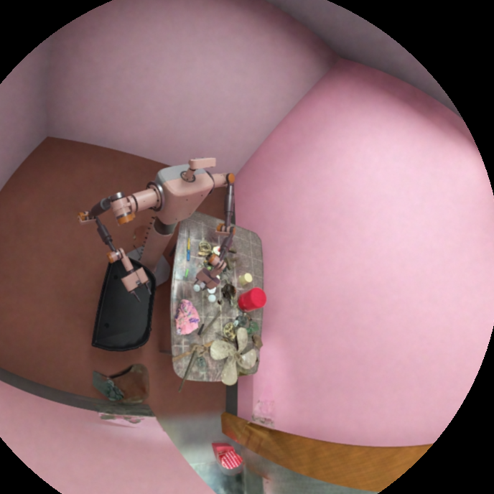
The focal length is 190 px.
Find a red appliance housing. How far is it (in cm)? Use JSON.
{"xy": [258, 298], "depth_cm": 137.5}
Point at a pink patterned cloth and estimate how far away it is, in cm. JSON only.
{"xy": [187, 319], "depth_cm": 122.4}
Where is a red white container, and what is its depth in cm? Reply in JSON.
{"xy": [228, 457], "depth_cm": 132.2}
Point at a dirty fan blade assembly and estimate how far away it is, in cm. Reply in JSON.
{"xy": [221, 351], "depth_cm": 122.7}
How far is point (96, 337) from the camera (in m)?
1.164
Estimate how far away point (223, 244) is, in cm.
118.7
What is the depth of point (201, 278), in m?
1.233
